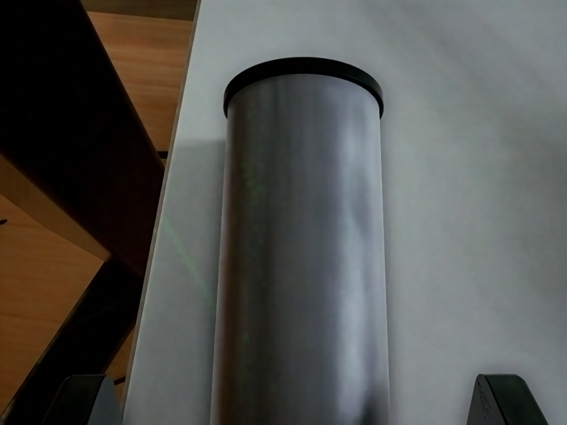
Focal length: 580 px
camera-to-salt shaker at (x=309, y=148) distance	10.2 cm.
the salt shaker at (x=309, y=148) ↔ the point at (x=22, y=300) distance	86.3 cm.
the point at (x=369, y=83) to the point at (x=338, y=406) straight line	5.9 cm.
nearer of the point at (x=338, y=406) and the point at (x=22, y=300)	The point at (x=338, y=406).
